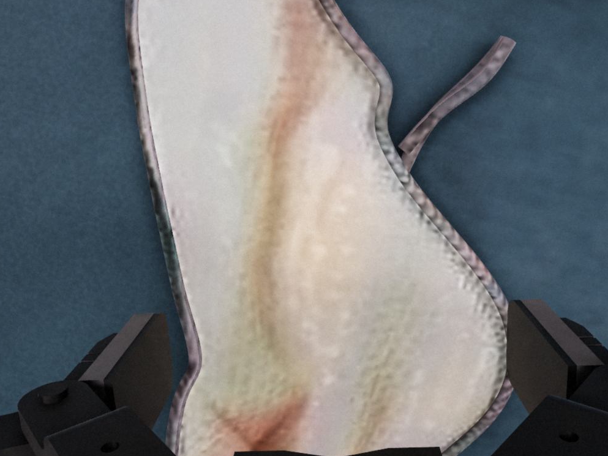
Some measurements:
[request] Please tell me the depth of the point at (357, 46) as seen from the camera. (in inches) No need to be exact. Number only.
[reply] 9
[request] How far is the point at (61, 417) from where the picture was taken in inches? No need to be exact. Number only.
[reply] 4
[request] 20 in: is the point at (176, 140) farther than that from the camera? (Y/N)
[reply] N
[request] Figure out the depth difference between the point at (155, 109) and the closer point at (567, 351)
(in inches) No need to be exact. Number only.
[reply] 5
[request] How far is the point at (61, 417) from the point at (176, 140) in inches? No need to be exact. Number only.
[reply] 6
